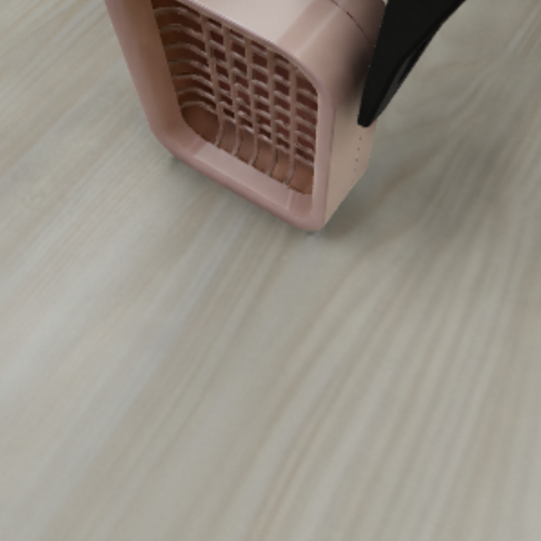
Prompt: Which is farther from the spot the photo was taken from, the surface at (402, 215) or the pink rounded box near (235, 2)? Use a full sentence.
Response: Of the surface at (402, 215) and the pink rounded box near (235, 2), the one with the larger depth is the surface at (402, 215).

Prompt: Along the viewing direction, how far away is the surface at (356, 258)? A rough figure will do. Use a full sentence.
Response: The depth of the surface at (356, 258) is 0.29 m.

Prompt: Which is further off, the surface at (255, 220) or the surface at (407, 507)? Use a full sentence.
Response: Of the surface at (255, 220) and the surface at (407, 507), the more distant from the viewpoint is the surface at (255, 220).

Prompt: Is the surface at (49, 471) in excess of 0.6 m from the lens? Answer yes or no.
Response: no

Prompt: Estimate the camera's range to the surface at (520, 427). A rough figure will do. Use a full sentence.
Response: Relative to the camera, the surface at (520, 427) sits at a depth of 0.26 m.

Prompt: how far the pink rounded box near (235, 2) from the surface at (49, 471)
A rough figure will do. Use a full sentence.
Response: distance from the pink rounded box near (235, 2) to the surface at (49, 471) is roughly 0.17 m

